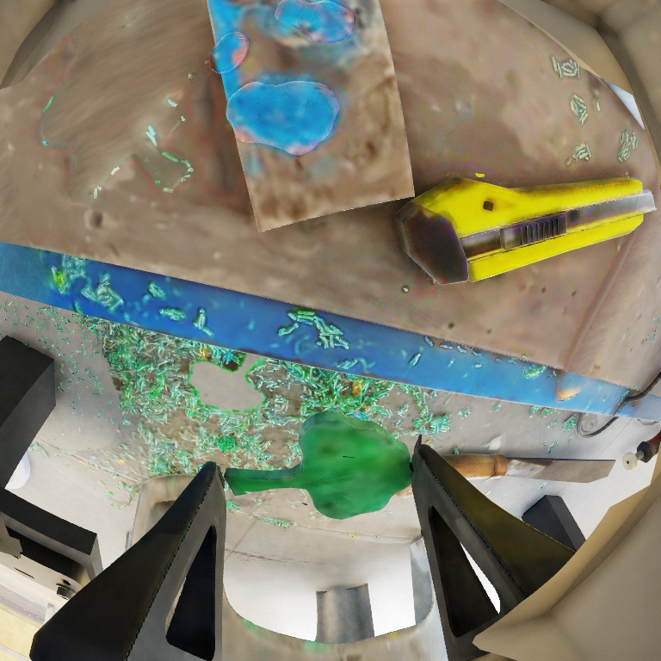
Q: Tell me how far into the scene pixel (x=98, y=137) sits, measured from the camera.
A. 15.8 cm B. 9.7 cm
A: B
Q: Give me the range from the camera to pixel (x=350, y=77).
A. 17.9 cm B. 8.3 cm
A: B
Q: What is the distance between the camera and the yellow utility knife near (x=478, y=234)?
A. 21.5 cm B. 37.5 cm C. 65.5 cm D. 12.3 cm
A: D
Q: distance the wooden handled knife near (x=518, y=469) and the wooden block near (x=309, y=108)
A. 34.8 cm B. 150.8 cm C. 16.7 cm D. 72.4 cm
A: A
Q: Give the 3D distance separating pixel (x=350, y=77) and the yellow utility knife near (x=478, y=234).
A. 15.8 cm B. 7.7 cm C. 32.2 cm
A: B
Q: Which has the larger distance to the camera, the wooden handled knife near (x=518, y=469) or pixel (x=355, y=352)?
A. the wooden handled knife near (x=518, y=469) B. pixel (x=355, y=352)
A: A
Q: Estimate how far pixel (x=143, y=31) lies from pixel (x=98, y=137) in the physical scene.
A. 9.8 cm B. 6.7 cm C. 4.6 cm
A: C
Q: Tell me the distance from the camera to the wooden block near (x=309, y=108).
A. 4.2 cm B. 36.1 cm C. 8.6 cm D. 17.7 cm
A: C
